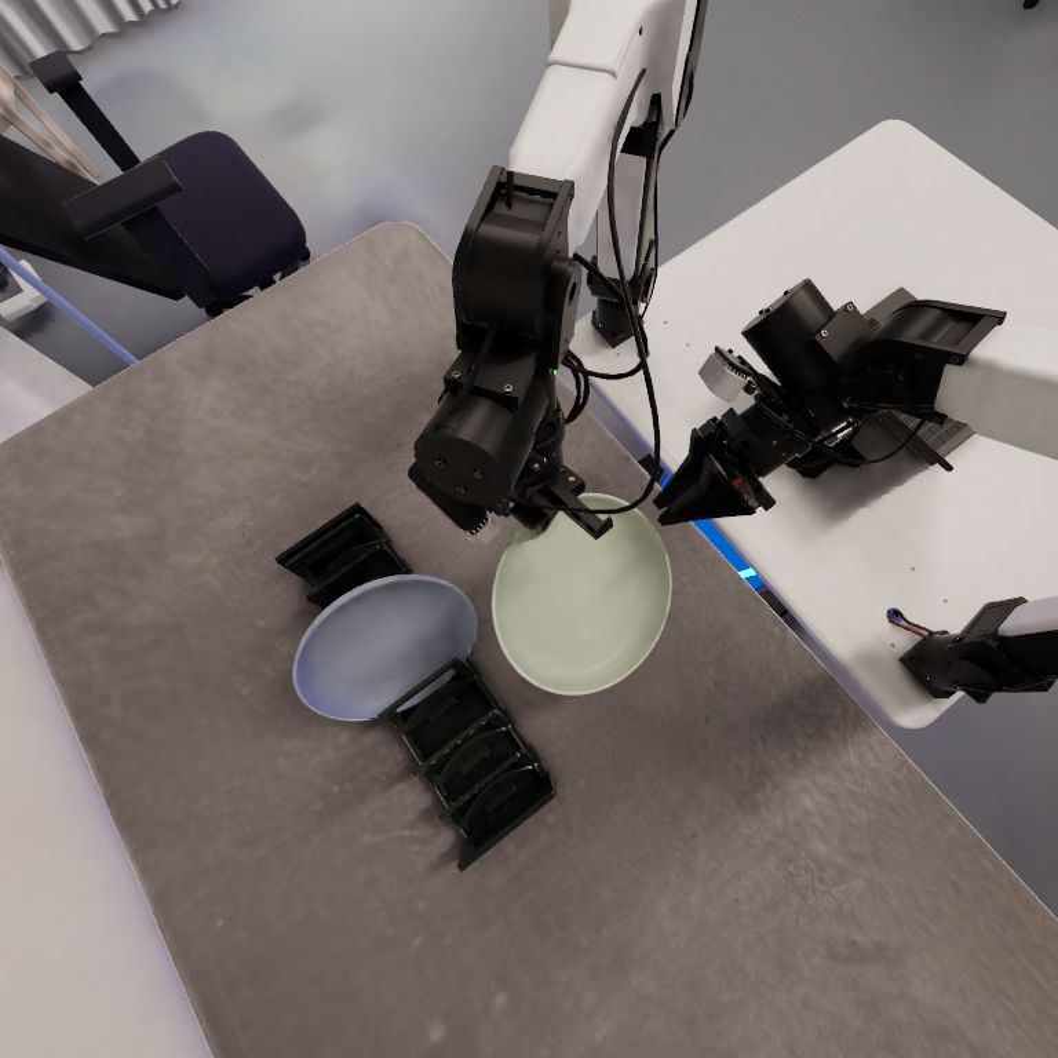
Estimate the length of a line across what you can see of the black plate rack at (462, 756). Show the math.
True size ~ 17.3 cm
Edges: (413, 687), (512, 831)
Apparent size = sqrt((512 - 413)**2 + (831 - 687)**2) = 175 px
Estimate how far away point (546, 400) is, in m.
0.326
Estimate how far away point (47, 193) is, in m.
1.079
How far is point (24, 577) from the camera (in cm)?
68.9
